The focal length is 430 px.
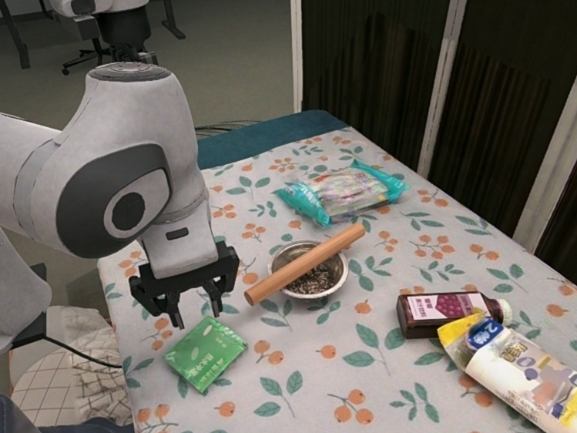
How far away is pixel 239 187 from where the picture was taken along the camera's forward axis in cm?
97.5

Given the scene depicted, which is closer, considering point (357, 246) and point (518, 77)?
point (357, 246)

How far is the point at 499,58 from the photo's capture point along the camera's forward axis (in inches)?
41.60

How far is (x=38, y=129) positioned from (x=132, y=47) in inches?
13.67

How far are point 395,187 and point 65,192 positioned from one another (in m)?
0.701

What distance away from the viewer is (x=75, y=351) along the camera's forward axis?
0.863 metres

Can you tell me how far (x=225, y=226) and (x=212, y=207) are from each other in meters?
0.072

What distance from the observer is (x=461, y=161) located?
129.0cm

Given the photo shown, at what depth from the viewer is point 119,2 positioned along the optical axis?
0.604 meters

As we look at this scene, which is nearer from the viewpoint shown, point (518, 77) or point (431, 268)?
point (431, 268)

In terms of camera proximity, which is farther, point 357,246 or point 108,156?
point 357,246

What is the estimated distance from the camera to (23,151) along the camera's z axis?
1.089 feet

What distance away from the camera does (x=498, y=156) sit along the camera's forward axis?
112.5 centimetres

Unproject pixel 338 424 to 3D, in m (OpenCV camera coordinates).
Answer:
(0.065, 0.269, 0.556)

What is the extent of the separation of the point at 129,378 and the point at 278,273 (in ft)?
0.862

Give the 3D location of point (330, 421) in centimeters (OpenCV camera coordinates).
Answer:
(5.4, 26.7, 55.9)

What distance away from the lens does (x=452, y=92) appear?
1271 millimetres
